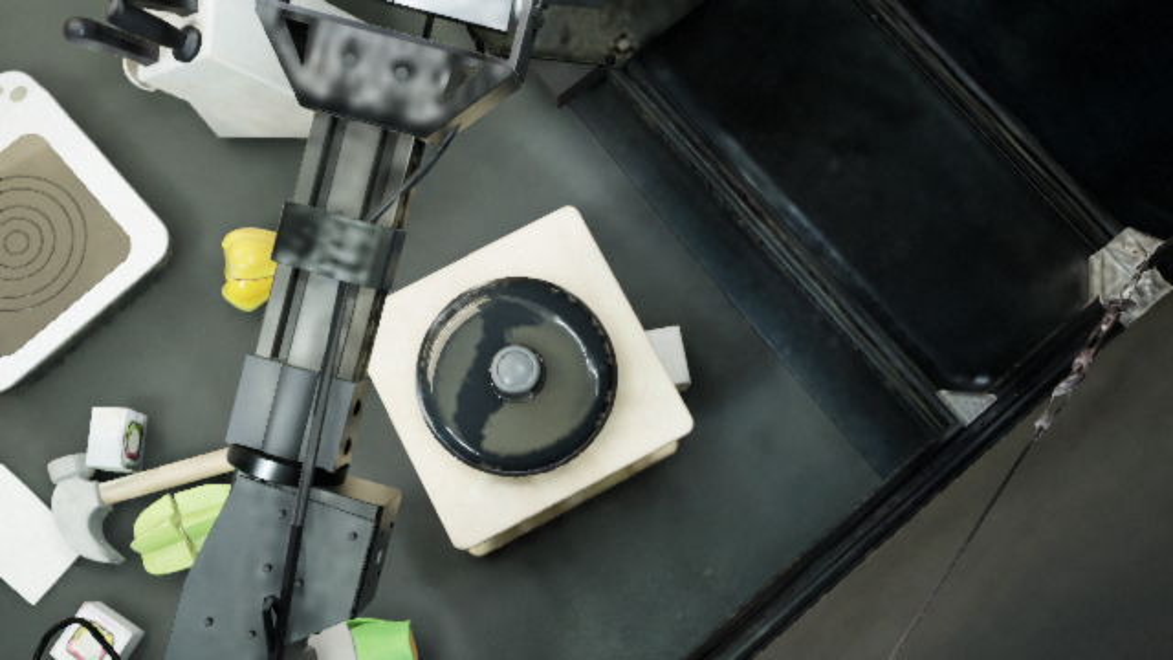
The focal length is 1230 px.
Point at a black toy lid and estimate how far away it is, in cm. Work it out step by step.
Position in the image: (543, 407)
Endpoints: (414, 377), (617, 377)
Apparent size = 617 - 414 = 203 px
Actual size ≈ 11.4 cm
Distance = focal length * actual size / apparent size = 1230 * 11.4 / 203 = 69.1 cm
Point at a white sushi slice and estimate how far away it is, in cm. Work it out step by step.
Position in the image: (123, 439)
Endpoints: (113, 471), (120, 409)
Apparent size = sqrt((120 - 113)^2 + (471 - 409)^2) = 62 px
Actual size ≈ 4.0 cm
Distance = focal length * actual size / apparent size = 1230 * 4.0 / 62 = 79.4 cm
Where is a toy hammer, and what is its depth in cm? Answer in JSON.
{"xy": [77, 521], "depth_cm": 76.1}
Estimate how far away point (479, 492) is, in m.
0.68
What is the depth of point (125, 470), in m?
0.78
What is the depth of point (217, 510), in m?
0.75
